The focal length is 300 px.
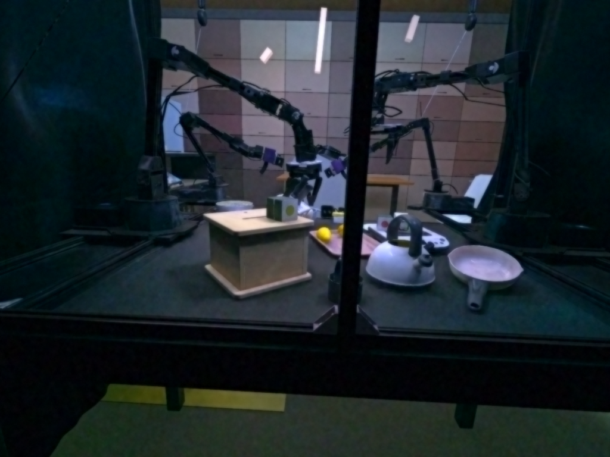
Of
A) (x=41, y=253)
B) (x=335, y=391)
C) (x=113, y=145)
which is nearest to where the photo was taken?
(x=335, y=391)

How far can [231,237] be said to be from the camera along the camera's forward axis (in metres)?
0.473

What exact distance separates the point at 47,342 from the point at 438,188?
1222 mm

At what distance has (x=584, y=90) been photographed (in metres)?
0.771

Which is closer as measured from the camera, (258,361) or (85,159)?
(258,361)

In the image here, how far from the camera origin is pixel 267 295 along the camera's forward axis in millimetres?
484

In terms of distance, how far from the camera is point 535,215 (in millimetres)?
704

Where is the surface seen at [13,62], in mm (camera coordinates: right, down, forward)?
(-591, -337, 605)

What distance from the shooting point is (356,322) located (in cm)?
34.7

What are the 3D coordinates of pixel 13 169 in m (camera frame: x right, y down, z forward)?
(-0.561, -0.114, 0.574)

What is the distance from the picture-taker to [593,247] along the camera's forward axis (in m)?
0.714

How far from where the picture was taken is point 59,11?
2.181ft

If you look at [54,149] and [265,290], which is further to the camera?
[54,149]

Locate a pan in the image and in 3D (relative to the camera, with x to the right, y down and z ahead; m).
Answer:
[485, 263], at (0.361, 0.070, 0.596)

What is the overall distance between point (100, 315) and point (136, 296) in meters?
0.090

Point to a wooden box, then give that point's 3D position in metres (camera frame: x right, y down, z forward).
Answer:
[270, 253], at (-0.056, 0.042, 0.491)

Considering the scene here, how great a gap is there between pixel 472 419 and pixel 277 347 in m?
1.151

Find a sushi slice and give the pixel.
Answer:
(282, 209)

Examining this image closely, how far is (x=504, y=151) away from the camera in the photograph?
1.014 metres

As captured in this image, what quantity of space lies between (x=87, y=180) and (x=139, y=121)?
0.250 meters
